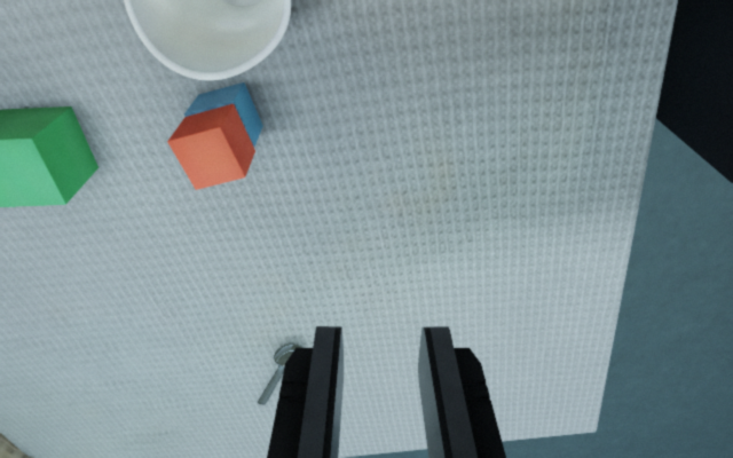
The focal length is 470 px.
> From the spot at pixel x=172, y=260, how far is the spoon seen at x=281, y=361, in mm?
162 millimetres
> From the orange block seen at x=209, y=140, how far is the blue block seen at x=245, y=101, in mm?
56 millimetres
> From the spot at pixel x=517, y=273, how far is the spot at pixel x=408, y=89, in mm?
206 millimetres
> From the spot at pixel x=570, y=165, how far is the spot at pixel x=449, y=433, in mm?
317 millimetres
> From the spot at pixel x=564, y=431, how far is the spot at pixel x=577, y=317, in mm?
217 millimetres
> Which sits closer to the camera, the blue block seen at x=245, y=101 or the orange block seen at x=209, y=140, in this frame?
the orange block
